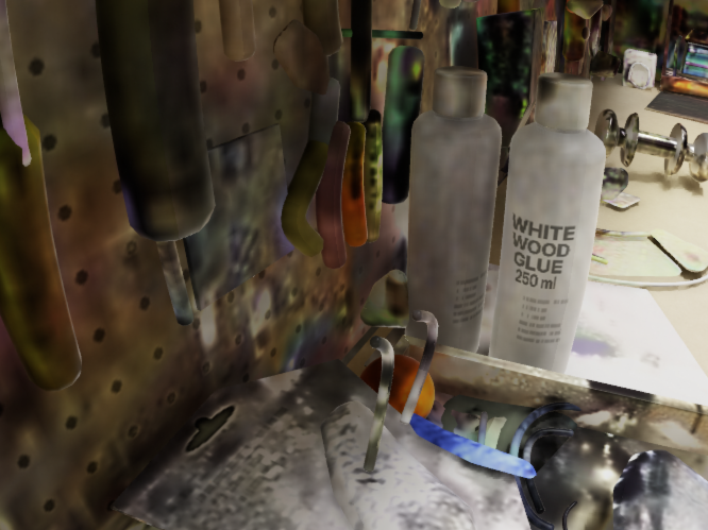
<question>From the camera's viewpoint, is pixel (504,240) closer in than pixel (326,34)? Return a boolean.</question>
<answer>false</answer>
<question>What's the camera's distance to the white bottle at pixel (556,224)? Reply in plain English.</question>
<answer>The distance between the lens and the white bottle at pixel (556,224) is 284 millimeters.</answer>
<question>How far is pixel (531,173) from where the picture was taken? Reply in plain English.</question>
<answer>As far as I can tell, pixel (531,173) is 278 millimeters from the camera.</answer>
